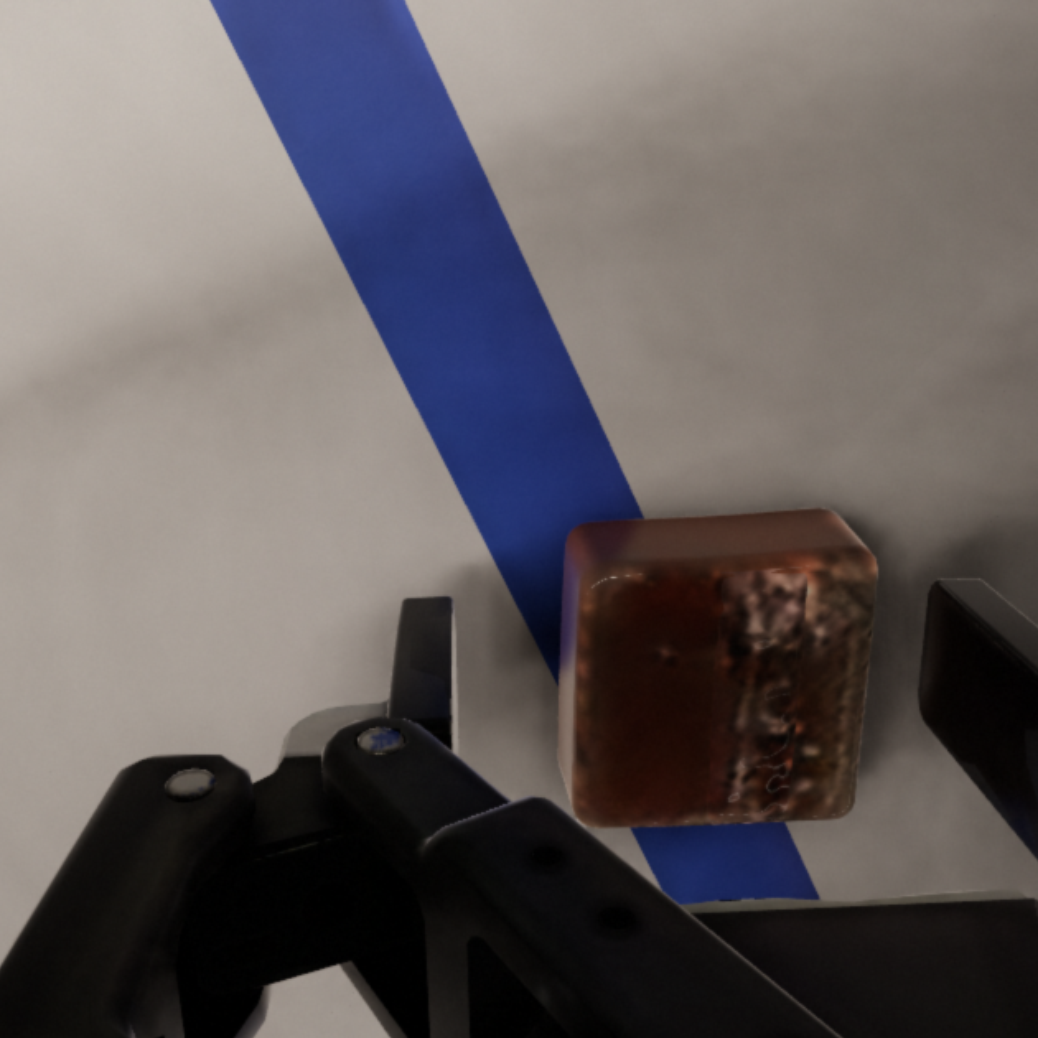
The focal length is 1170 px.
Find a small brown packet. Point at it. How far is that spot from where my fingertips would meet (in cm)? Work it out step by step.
Where the fingertips would meet: at (678, 629), depth ~ 17.3 cm
Small brown packet: at (696, 625), depth ~ 16.8 cm
Ahead = object depth - fingertip depth = 16.8 - 17.3 = -0.5 cm
Right of the fingertips ~ 0.2 cm
Down from the fingertips ~ -0.1 cm
Total distance = sqrt(ahead**2 + right**2 + down**2) = sqrt((-0.5)**2 + 0.2**2 + (-0.1)**2) = 0.5 cm
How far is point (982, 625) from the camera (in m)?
0.148
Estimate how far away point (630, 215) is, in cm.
16.7
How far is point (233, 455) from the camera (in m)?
0.176
